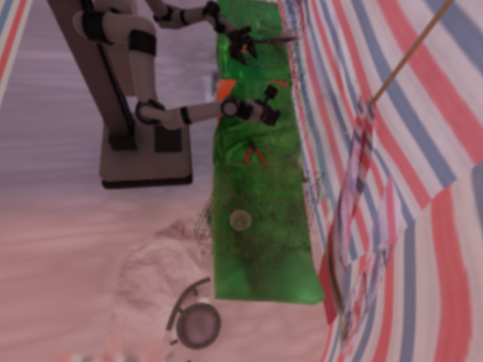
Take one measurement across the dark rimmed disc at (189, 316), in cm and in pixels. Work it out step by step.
Real size ≈ 22.8 cm
Opposite edges: (168, 322), (216, 310)
Size in the image = sqrt((216 - 168)^2 + (322 - 310)^2) = 49 px
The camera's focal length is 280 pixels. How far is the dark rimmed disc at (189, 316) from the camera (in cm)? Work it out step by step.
Distance from the camera = focal length * real size / size in the image = 280 * 22.8 / 49 = 130.3 cm
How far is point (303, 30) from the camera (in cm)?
191.4
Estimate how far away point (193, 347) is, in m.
1.29
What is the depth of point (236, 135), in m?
1.53
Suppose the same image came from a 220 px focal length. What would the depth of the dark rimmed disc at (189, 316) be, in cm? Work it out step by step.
Distance from the camera = focal length * real size / size in the image = 220 * 22.8 / 49 = 102.4 cm
